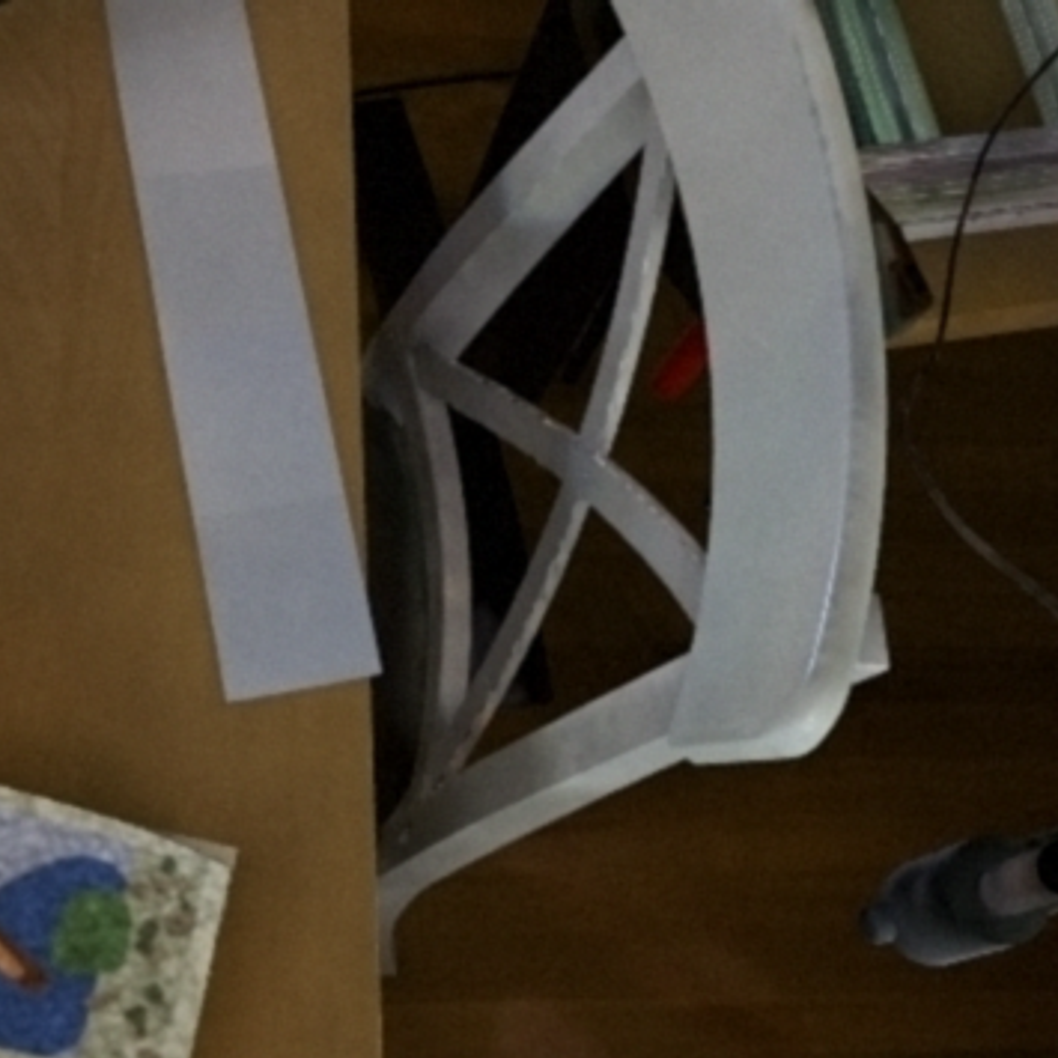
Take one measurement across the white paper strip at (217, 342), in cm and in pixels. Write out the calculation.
True size ≈ 7.3 cm
Opposite edges: (164, 352), (309, 326)
Size in the image = √((309 - 164)² + (352 - 326)²) = 147 px
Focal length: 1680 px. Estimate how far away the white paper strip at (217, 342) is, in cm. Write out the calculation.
Depth = focal length × true size / size in the image = 1680 × 7.3 / 147 = 83.4 cm
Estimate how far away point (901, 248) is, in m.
0.801
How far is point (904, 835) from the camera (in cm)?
161.9
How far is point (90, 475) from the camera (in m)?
0.788
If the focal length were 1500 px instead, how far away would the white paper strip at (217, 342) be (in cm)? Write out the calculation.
Depth = focal length × true size / size in the image = 1500 × 7.3 / 147 = 74.5 cm
